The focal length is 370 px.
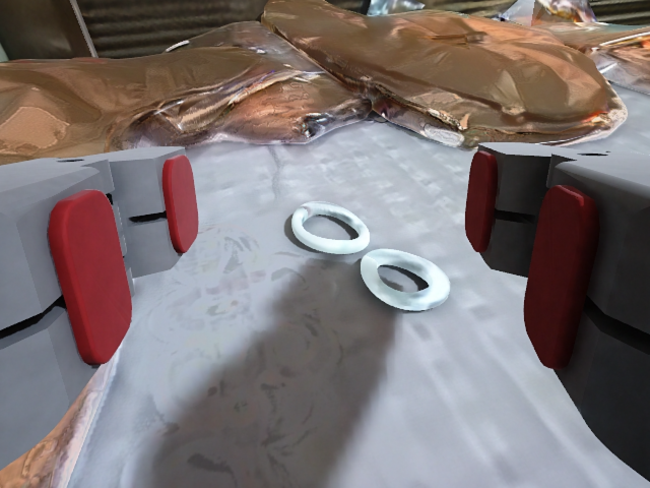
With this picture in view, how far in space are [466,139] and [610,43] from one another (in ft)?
0.971

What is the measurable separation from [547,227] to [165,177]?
10.0 cm

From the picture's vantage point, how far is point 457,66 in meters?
0.346

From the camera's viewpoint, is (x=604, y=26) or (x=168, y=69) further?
(x=604, y=26)

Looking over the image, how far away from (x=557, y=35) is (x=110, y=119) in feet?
2.004

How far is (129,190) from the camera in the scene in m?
0.104

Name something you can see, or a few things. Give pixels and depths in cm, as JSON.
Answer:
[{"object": "white ring", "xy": [332, 244], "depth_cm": 20.1}]

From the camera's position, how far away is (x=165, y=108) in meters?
0.305

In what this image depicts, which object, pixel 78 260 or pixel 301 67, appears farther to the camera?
pixel 301 67

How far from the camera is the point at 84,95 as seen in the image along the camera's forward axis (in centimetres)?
30.0

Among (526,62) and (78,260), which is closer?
(78,260)

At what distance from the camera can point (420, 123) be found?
1.026ft

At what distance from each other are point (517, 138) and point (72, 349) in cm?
31.4

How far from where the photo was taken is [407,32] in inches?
17.17

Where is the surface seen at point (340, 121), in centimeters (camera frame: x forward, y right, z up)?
(33.8, 1.4, 11.1)

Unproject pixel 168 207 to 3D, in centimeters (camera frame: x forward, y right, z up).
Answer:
(11.3, -4.7, 1.1)

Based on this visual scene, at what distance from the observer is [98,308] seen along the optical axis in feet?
0.218

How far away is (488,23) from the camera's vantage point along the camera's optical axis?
0.469m
